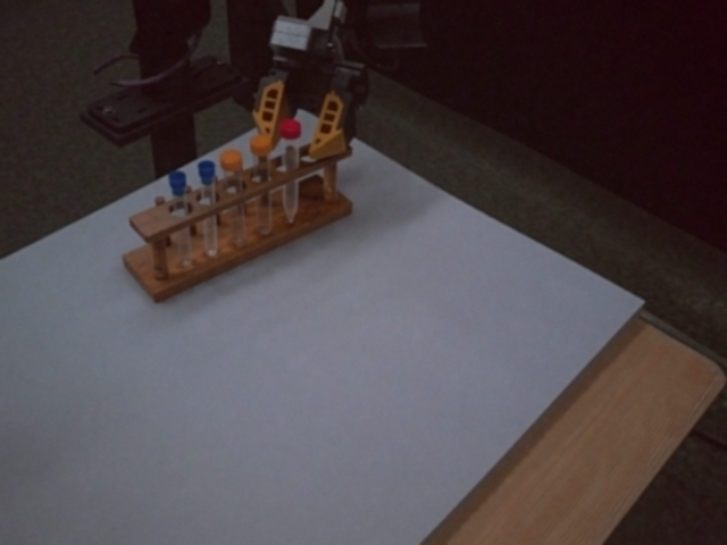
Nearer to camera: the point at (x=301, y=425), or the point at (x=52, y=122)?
the point at (x=301, y=425)

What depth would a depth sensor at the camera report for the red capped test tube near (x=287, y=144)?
approximately 80.8 cm

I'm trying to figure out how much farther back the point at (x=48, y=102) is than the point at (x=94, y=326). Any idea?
approximately 136.5 cm

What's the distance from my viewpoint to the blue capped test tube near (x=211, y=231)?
approximately 81.2 cm

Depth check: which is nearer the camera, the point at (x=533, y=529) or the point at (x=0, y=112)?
the point at (x=533, y=529)

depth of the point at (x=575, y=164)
approximately 181.1 cm

